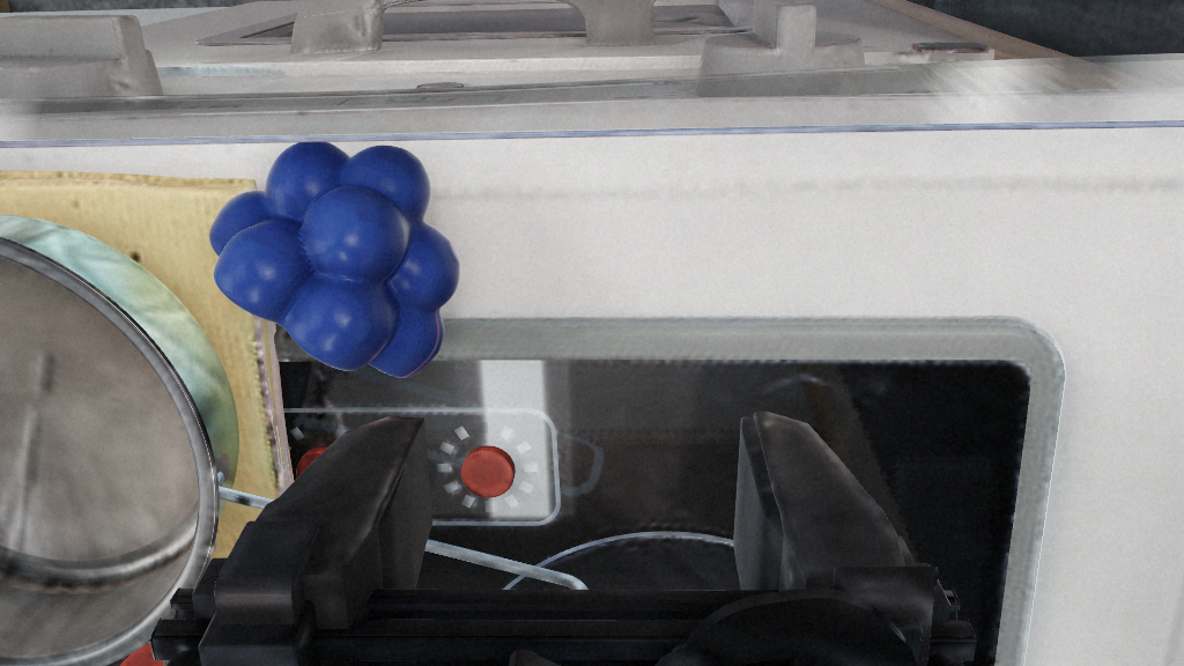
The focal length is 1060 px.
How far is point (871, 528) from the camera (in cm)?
13.4
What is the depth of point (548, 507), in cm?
23.8
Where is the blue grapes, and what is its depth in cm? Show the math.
Position in the image: (288, 260)
Endpoints: (209, 237), (460, 270)
Span in the image = sqrt((460 - 209)**2 + (270 - 237)**2) = 253 px
Actual span ~ 4.6 cm
Distance = focal length * actual span / span in the image = 1060 * 4.6 / 253 = 19.3 cm
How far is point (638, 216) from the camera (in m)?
0.217
